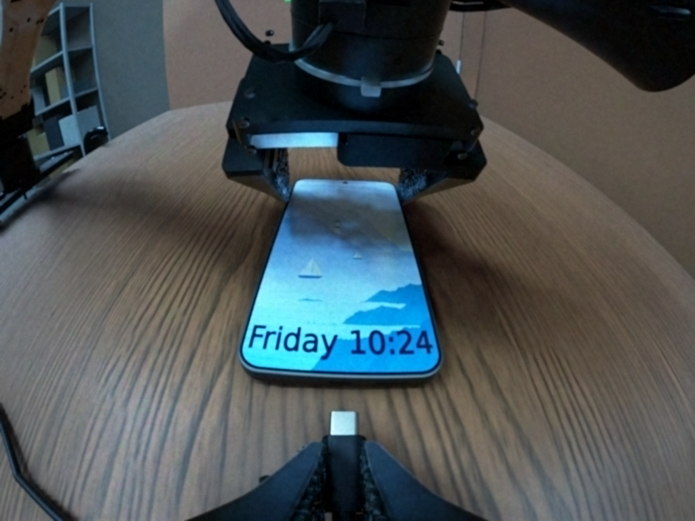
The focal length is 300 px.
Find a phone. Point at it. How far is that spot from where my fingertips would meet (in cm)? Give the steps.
Where the fingertips would meet: at (343, 461), depth ≈ 6.4 cm
Phone: at (315, 320), depth ≈ 11.3 cm
Ahead = object depth - fingertip depth = 11.3 - 6.4 = 4.9 cm
Right of the fingertips ≈ -1.2 cm
Down from the fingertips ≈ -2.7 cm
Straight-line distance = √(ahead² + right² + down²) = √(4.9² + (-1.2)² + (-2.7)²) = 5.7 cm
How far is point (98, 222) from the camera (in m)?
0.192
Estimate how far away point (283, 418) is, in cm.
9.0
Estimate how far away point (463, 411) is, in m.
0.092
